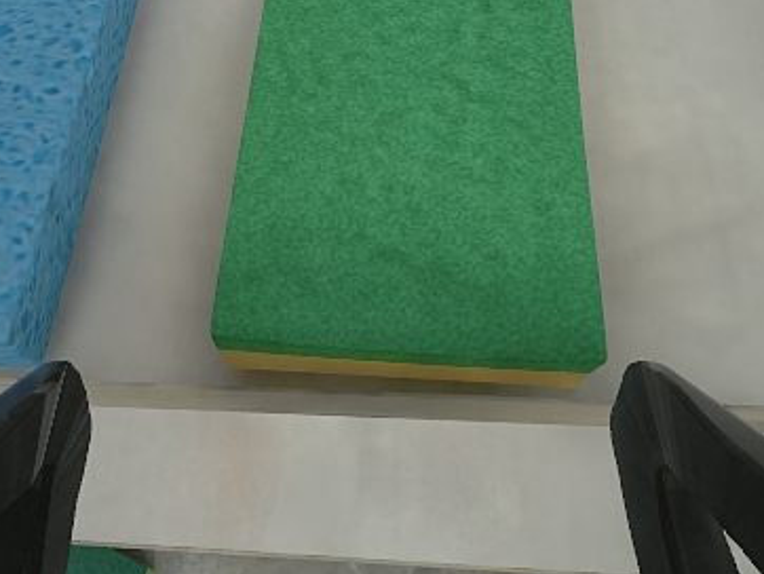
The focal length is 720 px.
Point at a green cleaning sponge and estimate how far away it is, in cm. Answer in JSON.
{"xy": [404, 245], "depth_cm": 13.1}
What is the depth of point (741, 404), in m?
0.14
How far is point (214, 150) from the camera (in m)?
0.17
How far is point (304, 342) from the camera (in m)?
0.12
